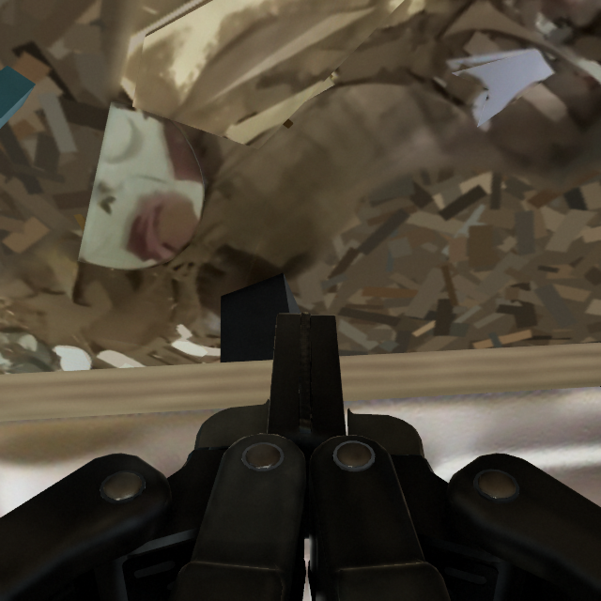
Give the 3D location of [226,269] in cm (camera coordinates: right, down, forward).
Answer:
(-12.1, -5.0, 116.1)

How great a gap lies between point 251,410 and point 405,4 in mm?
934

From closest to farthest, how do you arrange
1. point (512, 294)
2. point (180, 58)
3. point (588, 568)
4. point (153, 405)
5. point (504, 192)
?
1. point (588, 568)
2. point (153, 405)
3. point (180, 58)
4. point (504, 192)
5. point (512, 294)

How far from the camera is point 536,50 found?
958 mm

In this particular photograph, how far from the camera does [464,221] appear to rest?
46.05 inches

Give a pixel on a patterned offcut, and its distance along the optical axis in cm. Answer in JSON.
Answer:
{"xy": [159, 165], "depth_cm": 100.3}

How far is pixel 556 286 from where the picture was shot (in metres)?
1.255

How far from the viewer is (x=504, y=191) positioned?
112.7cm

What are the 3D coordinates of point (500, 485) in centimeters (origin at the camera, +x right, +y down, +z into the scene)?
(2.6, 2.4, 9.1)

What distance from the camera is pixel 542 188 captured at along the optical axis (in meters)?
1.107

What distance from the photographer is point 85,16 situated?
877 mm

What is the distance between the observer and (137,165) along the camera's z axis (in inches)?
39.39

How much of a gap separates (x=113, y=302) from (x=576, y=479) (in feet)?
3.580

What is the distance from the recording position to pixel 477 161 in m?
1.097

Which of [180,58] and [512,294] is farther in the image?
[512,294]

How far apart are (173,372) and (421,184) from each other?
0.999m

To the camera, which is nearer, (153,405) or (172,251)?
(153,405)

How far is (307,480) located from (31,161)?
40.18 inches
